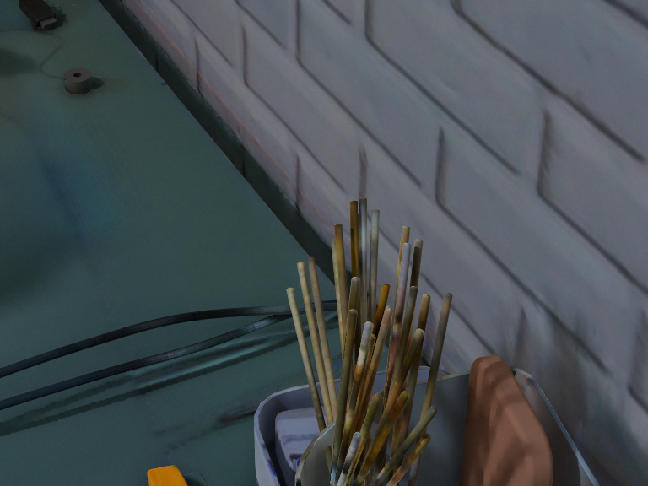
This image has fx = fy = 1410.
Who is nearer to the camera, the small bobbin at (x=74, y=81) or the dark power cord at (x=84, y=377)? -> dark power cord
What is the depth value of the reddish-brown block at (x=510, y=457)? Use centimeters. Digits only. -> 59.6
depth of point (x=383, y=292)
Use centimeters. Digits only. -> 55.9
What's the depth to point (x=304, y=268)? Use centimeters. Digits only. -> 64.2
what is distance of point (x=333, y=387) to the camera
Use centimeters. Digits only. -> 63.7
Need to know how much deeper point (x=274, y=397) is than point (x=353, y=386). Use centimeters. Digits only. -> 16.4
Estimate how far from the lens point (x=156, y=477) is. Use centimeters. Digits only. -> 72.4
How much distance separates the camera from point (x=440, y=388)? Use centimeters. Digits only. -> 63.8
